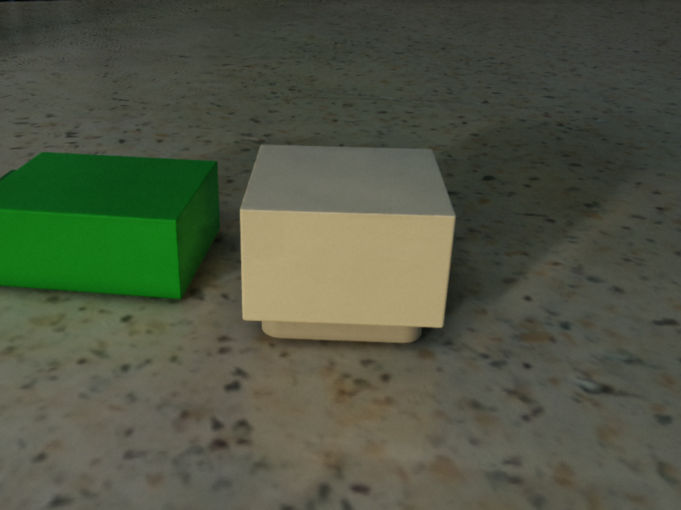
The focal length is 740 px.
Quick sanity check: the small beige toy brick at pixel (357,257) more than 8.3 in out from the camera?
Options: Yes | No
No
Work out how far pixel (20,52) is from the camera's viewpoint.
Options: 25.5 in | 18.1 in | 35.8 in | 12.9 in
12.9 in
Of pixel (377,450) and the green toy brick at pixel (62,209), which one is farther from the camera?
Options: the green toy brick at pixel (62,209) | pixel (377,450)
the green toy brick at pixel (62,209)
